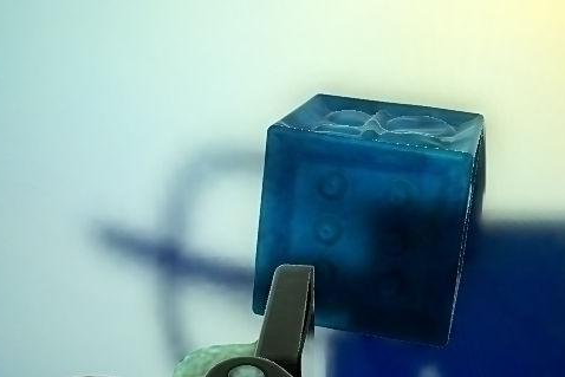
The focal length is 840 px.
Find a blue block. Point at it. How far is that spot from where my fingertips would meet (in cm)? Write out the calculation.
Where the fingertips would meet: pixel (517, 299), depth ~ 17.1 cm
Blue block: pixel (378, 261), depth ~ 22.7 cm
Forward = object depth - fingertip depth = 22.7 - 17.1 = 5.6 cm
Right of the fingertips ~ -2.6 cm
Down from the fingertips ~ -0.2 cm
Straight-line distance = sqrt(forward**2 + right**2 + down**2) = sqrt(5.6**2 + (-2.6)**2 + (-0.2)**2) = 6.2 cm
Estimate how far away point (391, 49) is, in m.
0.263
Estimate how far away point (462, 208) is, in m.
0.215
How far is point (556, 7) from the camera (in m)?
0.250
